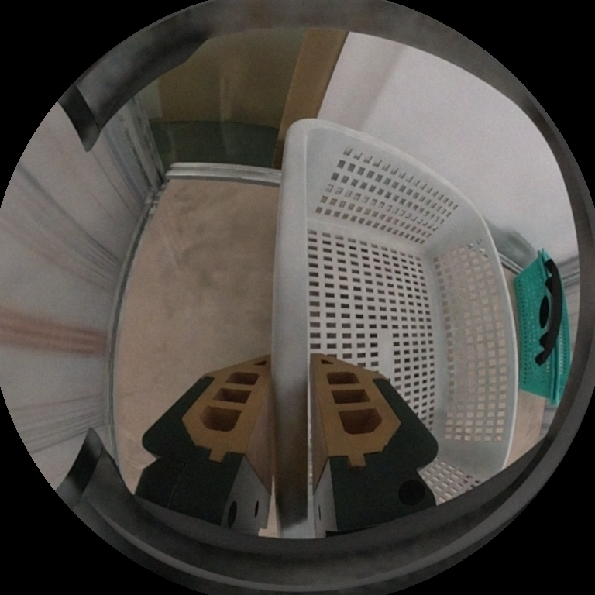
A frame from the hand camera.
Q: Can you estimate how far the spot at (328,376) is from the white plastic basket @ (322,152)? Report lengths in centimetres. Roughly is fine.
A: 17
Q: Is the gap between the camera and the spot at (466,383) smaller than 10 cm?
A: no
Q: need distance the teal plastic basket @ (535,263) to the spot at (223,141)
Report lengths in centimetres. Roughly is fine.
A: 177
